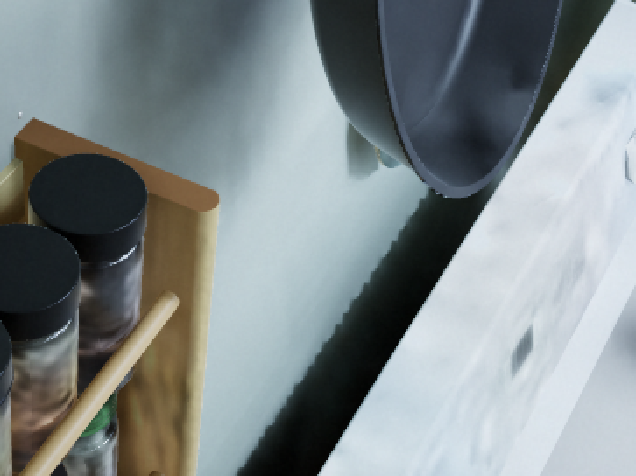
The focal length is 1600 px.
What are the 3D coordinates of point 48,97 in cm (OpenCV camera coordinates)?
(-11.7, -6.1, 69.1)

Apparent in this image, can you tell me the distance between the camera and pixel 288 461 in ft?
4.65

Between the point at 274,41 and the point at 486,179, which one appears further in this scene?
the point at 274,41

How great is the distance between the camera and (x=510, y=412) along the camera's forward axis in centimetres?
134.0

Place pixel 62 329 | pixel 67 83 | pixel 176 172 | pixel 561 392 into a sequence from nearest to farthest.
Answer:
pixel 62 329 < pixel 67 83 < pixel 176 172 < pixel 561 392

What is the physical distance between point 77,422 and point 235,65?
317 mm

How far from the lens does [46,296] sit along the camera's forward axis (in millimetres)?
596

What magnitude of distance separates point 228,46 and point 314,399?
60.0 centimetres

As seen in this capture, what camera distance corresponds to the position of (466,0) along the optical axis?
87.7 cm

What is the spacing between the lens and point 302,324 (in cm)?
127.3

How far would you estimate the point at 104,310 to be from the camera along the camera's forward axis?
65.7 cm

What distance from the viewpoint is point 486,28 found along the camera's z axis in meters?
0.88

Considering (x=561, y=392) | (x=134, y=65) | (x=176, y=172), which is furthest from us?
(x=561, y=392)

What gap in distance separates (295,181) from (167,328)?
15.76 inches

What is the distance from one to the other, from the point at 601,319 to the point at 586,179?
0.797ft

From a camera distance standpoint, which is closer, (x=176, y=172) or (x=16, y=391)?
(x=16, y=391)

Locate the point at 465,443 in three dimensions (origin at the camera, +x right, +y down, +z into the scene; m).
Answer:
(0.115, 0.162, 1.260)

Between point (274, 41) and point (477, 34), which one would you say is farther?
point (274, 41)

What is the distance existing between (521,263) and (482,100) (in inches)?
19.71

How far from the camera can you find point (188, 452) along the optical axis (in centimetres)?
76.6

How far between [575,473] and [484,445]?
0.23 metres

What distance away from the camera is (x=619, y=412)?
1.56 m

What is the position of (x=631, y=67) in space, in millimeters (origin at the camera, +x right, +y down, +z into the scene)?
(301, -164, 1555)
